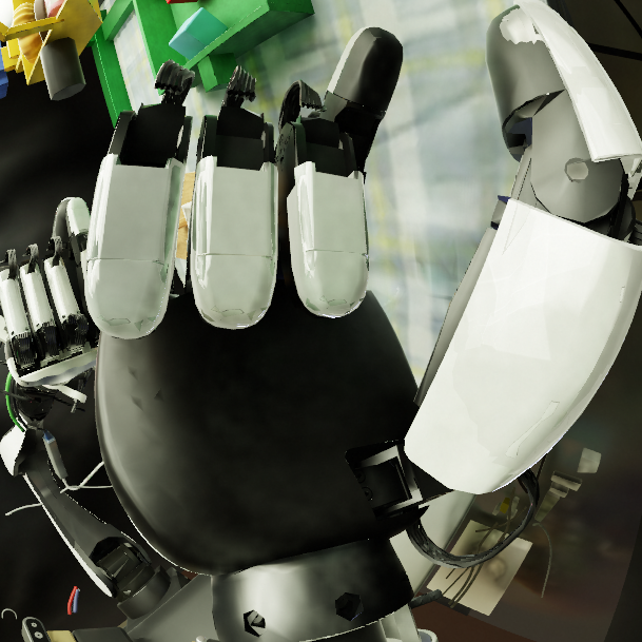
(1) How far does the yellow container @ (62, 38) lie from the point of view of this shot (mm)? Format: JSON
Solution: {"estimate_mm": 108}
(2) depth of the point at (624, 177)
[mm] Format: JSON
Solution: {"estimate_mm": 39}
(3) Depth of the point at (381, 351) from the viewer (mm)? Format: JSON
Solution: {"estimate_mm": 104}
